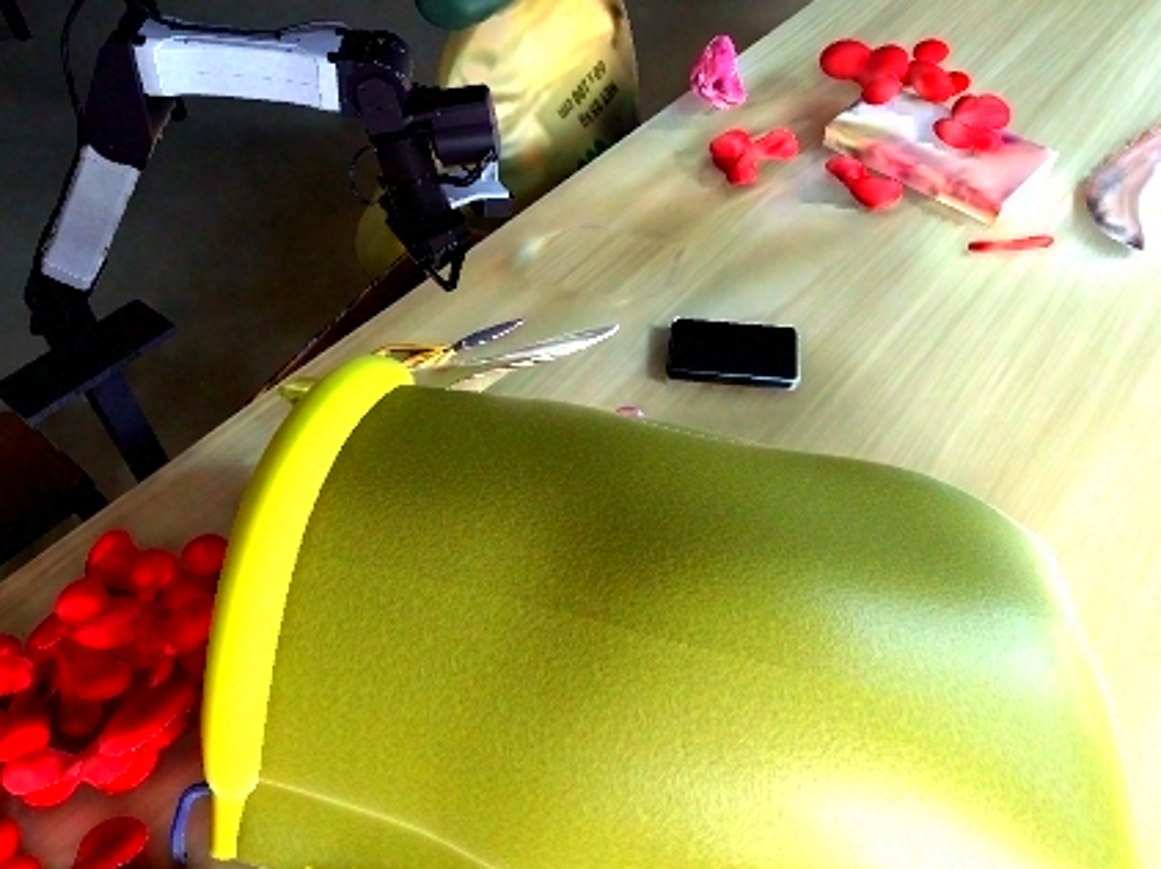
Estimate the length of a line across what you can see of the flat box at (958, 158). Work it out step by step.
Physical size ≈ 30.3 cm
Opposite edges: (850, 107), (1030, 192)
Size in pixels = √((1030 - 850)² + (192 - 107)²) = 199 px
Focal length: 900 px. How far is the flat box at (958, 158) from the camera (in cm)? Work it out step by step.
Depth = focal length × physical size / size in pixels = 900 × 30.3 / 199 = 137.0 cm
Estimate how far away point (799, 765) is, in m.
0.554
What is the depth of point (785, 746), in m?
0.554
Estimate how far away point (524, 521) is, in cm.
61.6
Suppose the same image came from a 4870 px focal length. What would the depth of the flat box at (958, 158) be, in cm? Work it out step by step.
Depth = focal length × physical size / size in pixels = 4870 × 30.3 / 199 = 741.5 cm
